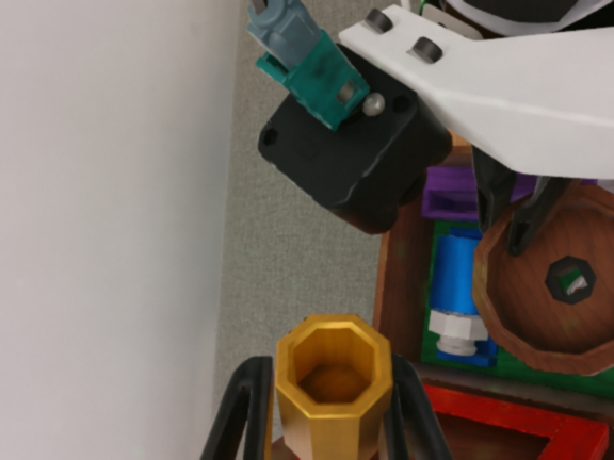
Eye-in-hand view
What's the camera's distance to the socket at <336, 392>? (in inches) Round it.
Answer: 4 in.
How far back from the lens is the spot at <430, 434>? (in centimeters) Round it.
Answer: It's roughly 9 cm from the lens.
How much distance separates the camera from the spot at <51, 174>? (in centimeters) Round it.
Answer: That's 65 cm.
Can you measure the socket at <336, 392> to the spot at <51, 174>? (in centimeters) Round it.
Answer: 62 cm
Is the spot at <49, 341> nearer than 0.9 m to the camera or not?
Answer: yes
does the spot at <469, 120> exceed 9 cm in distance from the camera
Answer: yes
